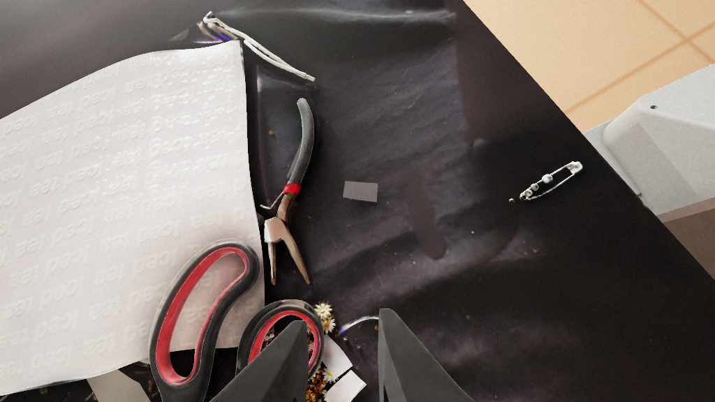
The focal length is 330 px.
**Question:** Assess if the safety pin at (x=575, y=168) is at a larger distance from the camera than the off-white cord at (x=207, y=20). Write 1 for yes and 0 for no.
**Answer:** 0

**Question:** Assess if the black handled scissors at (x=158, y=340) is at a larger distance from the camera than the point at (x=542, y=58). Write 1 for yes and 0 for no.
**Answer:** 0

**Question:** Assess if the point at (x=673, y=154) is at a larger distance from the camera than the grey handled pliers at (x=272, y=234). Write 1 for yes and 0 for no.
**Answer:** 1

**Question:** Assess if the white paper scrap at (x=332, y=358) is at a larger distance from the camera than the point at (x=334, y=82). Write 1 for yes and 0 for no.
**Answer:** 0

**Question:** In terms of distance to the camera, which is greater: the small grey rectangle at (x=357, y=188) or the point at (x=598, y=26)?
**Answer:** point at (x=598, y=26)

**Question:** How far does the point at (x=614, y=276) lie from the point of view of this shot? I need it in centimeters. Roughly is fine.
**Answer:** 17

